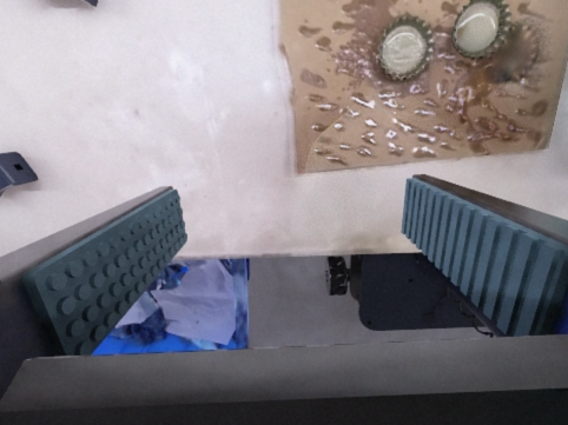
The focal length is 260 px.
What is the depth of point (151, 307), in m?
0.450
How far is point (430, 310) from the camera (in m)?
0.815
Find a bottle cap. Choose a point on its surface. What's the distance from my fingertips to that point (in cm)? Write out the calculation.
Where the fingertips would meet: pixel (293, 200), depth ≈ 11.6 cm
Bottle cap: pixel (398, 42), depth ≈ 14.9 cm
Ahead = object depth − fingertip depth = 14.9 − 11.6 = 3.3 cm
Right of the fingertips ≈ 6.0 cm
Down from the fingertips ≈ -9.1 cm
Straight-line distance = √(ahead² + right² + down²) = √(3.3² + 6.0² + (-9.1)²) = 11.4 cm
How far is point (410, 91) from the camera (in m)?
0.162
